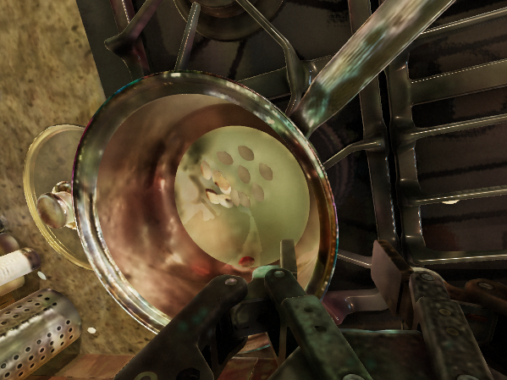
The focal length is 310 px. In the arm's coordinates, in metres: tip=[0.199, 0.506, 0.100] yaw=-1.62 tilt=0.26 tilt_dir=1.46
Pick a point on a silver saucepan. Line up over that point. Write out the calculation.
Silver saucepan: pixel (130, 219)
Where the gripper would land: (333, 252)
Gap right in the picture ≈ -0.168 m
Gap up in the picture ≈ -0.009 m (measured parallel to the ground, though from here the point appears above the landing spot)
Picture right, in the arm's axes = (cos(yaw), sin(yaw)) = (cos(-1.62), sin(-1.62)) = (-0.049, -0.999)
Picture up, in the arm's axes = (-sin(yaw), cos(yaw)) = (0.999, -0.049)
Move = gap right × picture right + gap up × picture up = -0.168 × (-0.049, -0.999) + (-0.009) × (0.999, -0.049) = (-0.001, 0.168) m
New position = tip + move = (0.199, 0.506) + (-0.001, 0.168) = (0.198, 0.674) m
Length of the move = √((-0.001)² + 0.168²) = 0.168 m
Lined up before moving (within 0.02 m)? 0.168 ≥ 0.02, so no
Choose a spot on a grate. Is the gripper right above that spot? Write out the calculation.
Grate: pixel (434, 87)
Where the gripper would land: (333, 252)
Gap right in the picture ≈ 0.059 m
Gap up in the picture ≈ 0.094 m
Picture right, in the arm's axes = (cos(yaw), sin(yaw)) = (cos(-1.62), sin(-1.62)) = (-0.049, -0.999)
Picture up, in the arm's axes = (-sin(yaw), cos(yaw)) = (0.999, -0.049)
Move = gap right × picture right + gap up × picture up = 0.059 × (-0.049, -0.999) + 0.094 × (0.999, -0.049) = (0.091, -0.064) m
New position = tip + move = (0.199, 0.506) + (0.091, -0.064) = (0.290, 0.442) m
Length of the move = √(0.091² + (-0.064)²) = 0.111 m
Lined up (within 0.02 m)? 0.111 ≥ 0.02, so no
